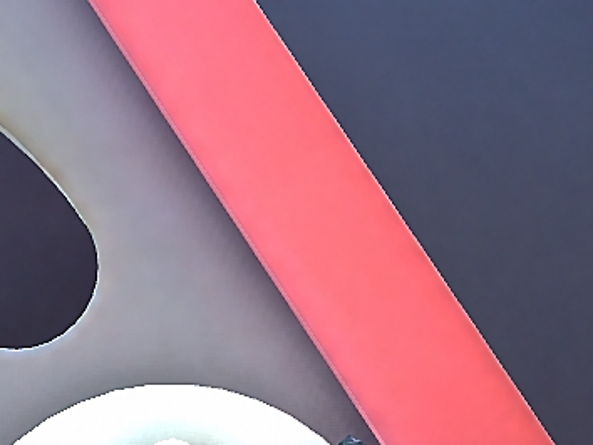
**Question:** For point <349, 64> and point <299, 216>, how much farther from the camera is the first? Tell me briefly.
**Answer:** It's 6.7 inches farther away.

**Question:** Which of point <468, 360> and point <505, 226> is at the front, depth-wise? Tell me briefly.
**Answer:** Point <468, 360> is closest.

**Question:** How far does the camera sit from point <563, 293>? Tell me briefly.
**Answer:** Approximately 11.3 inches.

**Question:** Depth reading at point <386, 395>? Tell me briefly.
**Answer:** It's 4.8 inches away.

